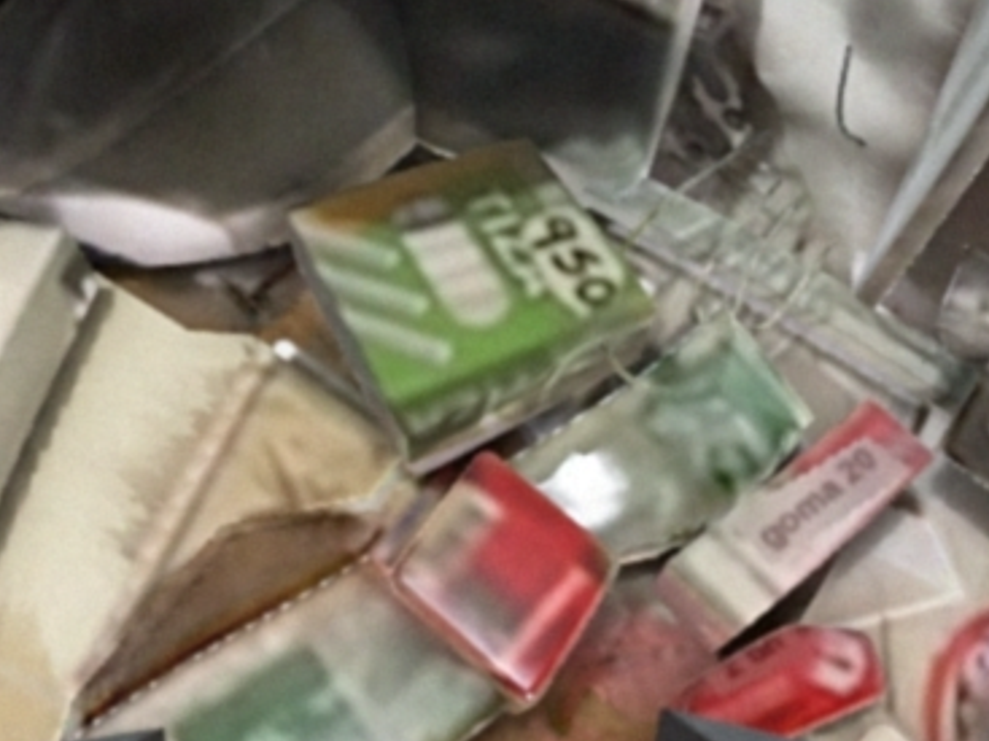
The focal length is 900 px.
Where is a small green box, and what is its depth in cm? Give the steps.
Location: (481, 297)
Opposite edges: (342, 347), (589, 217)
Size in the image = √((589 - 342)² + (347 - 217)²) = 279 px
Actual size ≈ 6.9 cm
Depth = focal length · actual size / size in the image = 900 · 6.9 / 279 = 22.3 cm
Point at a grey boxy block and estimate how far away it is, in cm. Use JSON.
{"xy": [513, 22], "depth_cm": 19.5}
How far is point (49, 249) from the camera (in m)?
0.209
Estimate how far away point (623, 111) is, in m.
0.203
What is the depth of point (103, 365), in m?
0.226
